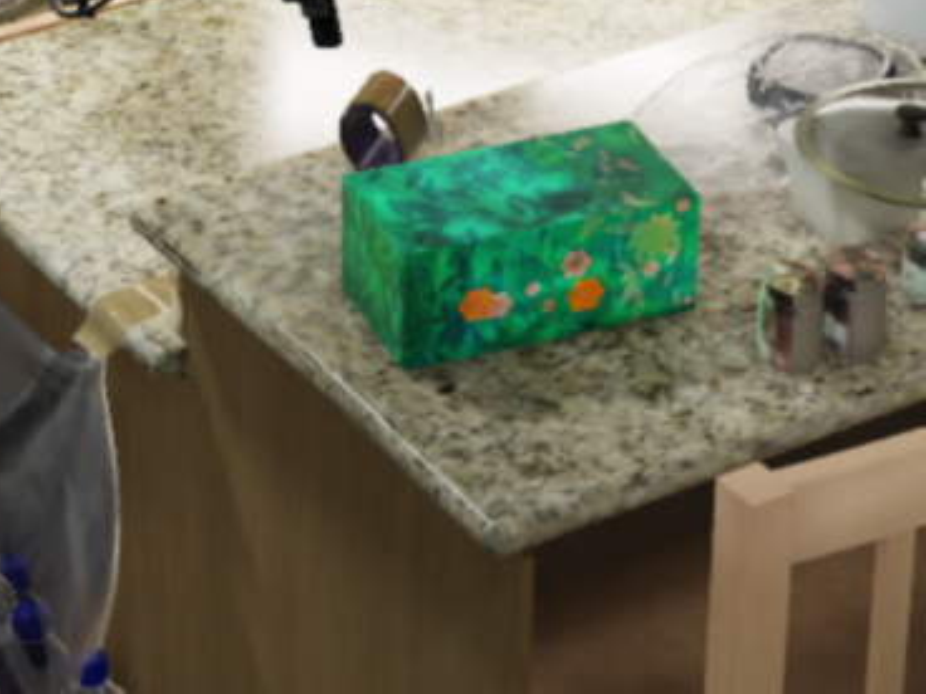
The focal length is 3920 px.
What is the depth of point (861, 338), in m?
2.65
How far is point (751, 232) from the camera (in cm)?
281.5
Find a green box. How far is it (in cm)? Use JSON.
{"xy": [471, 245], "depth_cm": 263.6}
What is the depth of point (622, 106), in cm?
298.1
